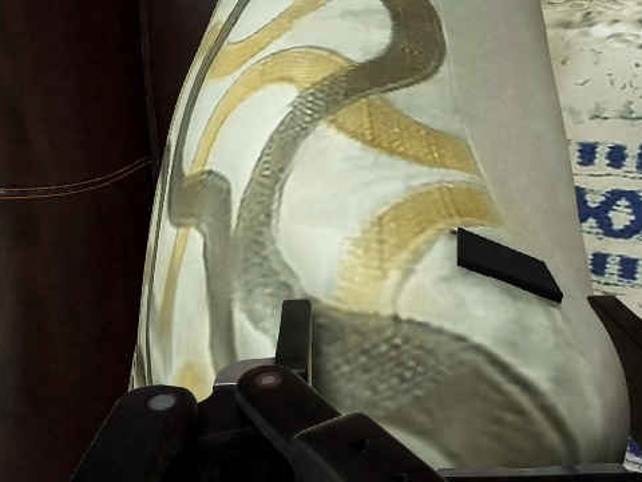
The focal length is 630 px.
Using depth, how far is the spot at pixel [431, 338] from the spot at pixel [494, 81]?
Answer:
137 mm.
Using depth, how far is the spot at pixel [352, 11] from the spot at pixel [582, 457]?
Answer:
189 mm.
Using depth, how far is the spot at pixel [423, 293] from the spot at pixel [498, 14]?
Answer:
190 mm.
Give me the difference in range between the spot at pixel [498, 14] and the spot at pixel [431, 338], the first being farther.
Answer:
148 mm.
how far away is the spot at pixel [494, 81] from the camera in this shot
Answer:
233 mm.
Which has the lower depth value, the spot at pixel [352, 11] or the spot at pixel [373, 413]?
Answer:
The spot at pixel [373, 413].
Quick one: depth of the spot at pixel [423, 293]?
Answer:
135 mm.
What's the camera depth reading for the spot at pixel [582, 457]?
Answer:
107 mm.
